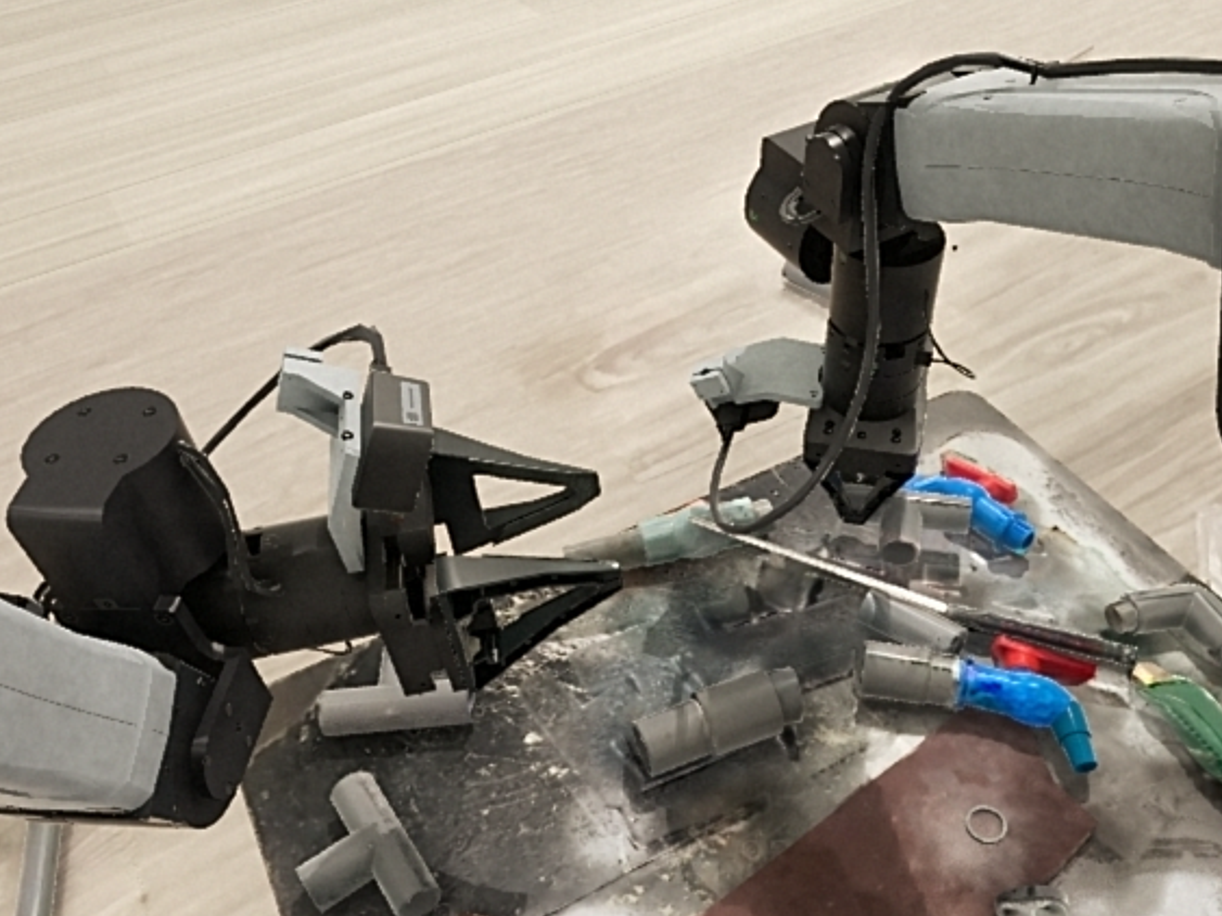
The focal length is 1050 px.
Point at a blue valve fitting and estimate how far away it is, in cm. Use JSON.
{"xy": [1036, 693], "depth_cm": 58.6}
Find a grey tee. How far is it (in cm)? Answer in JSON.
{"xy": [901, 524], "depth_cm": 66.0}
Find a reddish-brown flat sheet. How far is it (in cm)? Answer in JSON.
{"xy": [869, 888], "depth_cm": 54.4}
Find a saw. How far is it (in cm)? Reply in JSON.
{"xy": [1099, 650], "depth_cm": 62.0}
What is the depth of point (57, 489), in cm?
36.8
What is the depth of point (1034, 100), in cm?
40.1
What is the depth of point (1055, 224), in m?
0.410
